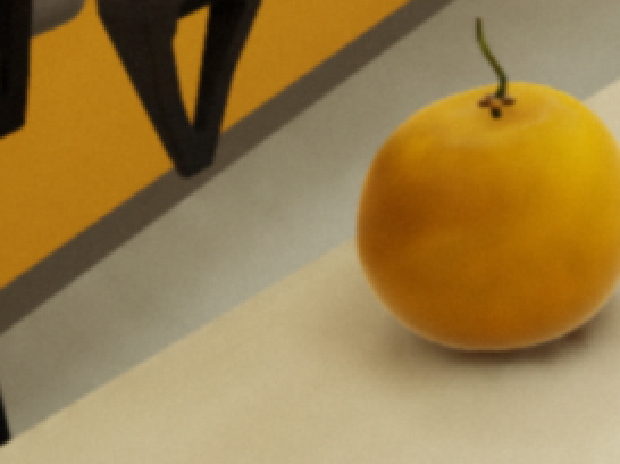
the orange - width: 7.2 centimetres
